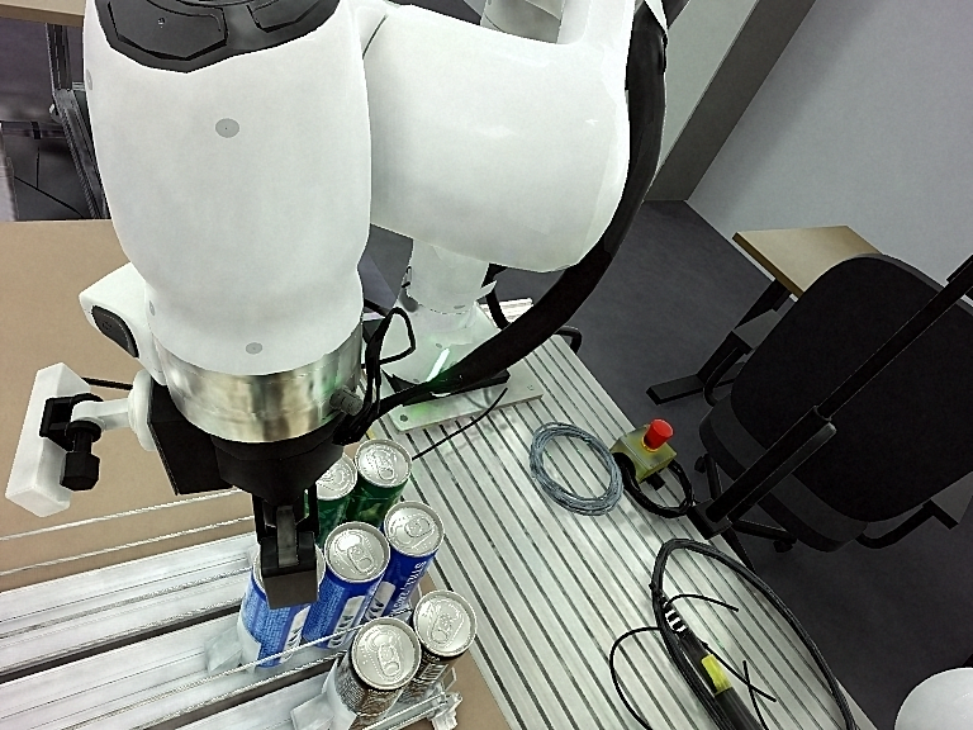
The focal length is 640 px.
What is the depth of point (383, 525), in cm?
52.6
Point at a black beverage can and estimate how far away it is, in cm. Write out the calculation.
Pixel: (389, 655)
Edge pixels: (351, 709), (405, 622)
Span in the image = √((405 - 351)² + (709 - 622)²) = 102 px
Actual span ≈ 7.5 cm
Depth = focal length × actual span / span in the image = 640 × 7.5 / 102 = 47.1 cm
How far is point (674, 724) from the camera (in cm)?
78.9
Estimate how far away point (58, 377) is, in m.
0.319
